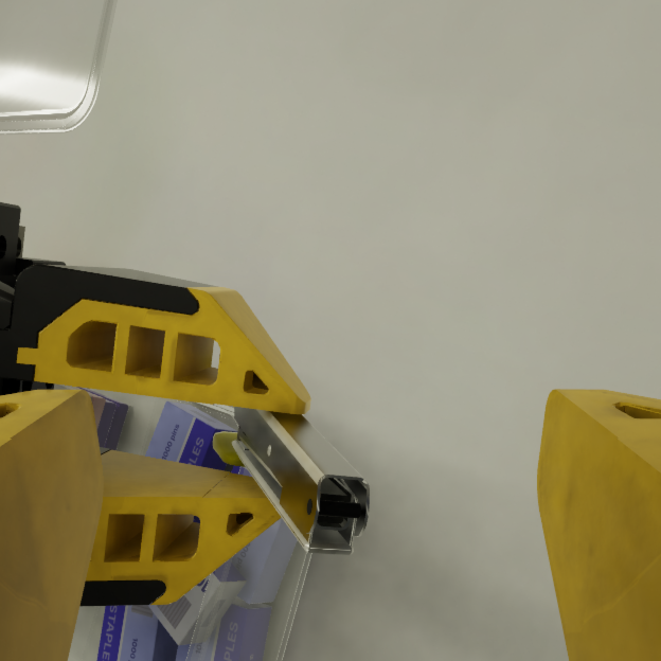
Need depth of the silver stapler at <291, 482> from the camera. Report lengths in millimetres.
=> 198 mm.
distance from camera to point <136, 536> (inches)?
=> 9.4 in.
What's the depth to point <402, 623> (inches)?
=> 12.4 in.
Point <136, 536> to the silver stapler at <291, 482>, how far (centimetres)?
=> 6.0 cm.
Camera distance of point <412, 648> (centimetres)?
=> 31.1 cm.
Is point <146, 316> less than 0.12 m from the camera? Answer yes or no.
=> No.
